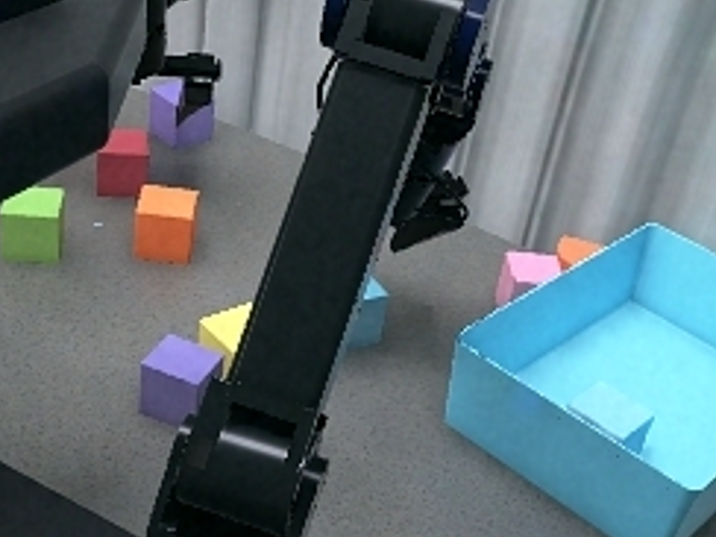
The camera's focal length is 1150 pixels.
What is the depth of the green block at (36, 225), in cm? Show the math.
True size: about 6.2 cm
Endpoints: (0, 225), (64, 225)
Size in the image = 64 - 0 = 64 px
Depth = focal length * true size / size in the image = 1150 * 6.2 / 64 = 111.4 cm
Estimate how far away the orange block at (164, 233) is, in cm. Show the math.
True size: about 7.6 cm
Endpoints: (163, 260), (168, 188)
Size in the image = sqrt((168 - 163)^2 + (260 - 188)^2) = 72 px
Depth = focal length * true size / size in the image = 1150 * 7.6 / 72 = 121.4 cm
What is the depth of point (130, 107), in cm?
146.5
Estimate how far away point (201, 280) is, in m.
1.182
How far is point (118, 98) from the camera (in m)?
0.677
